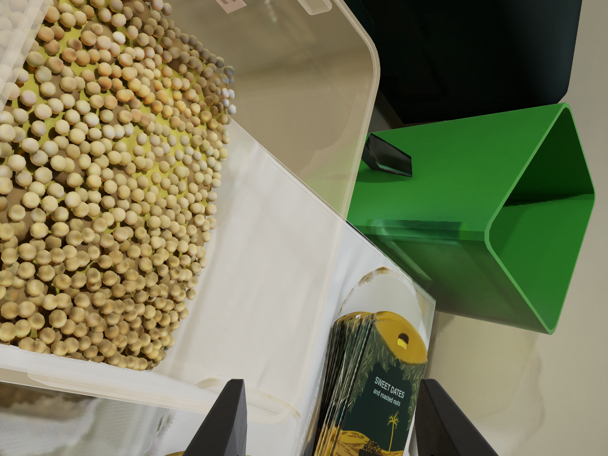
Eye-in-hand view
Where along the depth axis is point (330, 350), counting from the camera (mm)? Around 609 mm
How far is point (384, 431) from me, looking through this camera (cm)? Around 63.3 cm
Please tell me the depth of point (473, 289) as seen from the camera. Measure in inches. Around 34.8 in
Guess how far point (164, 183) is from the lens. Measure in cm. Around 36.0 cm
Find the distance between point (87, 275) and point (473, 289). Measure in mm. Around 707 mm
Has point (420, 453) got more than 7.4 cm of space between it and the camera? Yes
